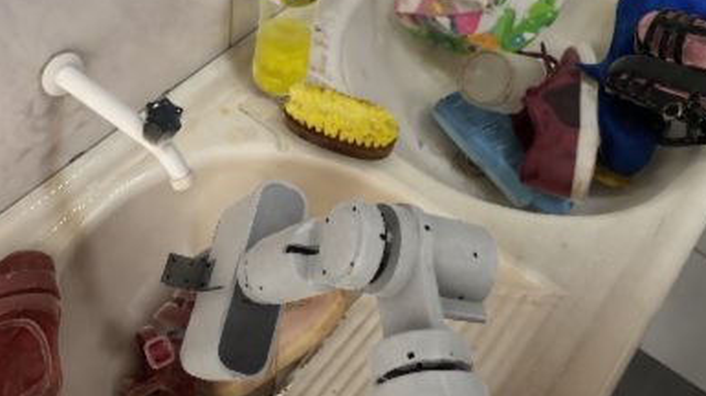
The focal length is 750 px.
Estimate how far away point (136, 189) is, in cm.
74.5
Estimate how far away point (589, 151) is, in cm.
85.0
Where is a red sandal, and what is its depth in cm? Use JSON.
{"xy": [13, 305], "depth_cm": 59.2}
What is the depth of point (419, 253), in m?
0.461
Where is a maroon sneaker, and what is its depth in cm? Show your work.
Pixel: (551, 123)
Opposite edges: (511, 122), (597, 122)
Span in pixels = 597 - 511 = 86 px
True span ≈ 10.4 cm
Distance = focal length · true span / span in pixels = 750 · 10.4 / 86 = 90.7 cm
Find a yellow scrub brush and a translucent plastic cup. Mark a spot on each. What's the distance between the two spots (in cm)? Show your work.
Yellow scrub brush: pixel (323, 120), depth ≈ 77.0 cm
Translucent plastic cup: pixel (486, 76), depth ≈ 92.2 cm
Offset across the image ≈ 22.0 cm
Depth offset = 92.2 - 77.0 = 15.2 cm
Distance = √(offset across the image² + depth offset²) = √(22.0² + 15.2²) = 26.7 cm
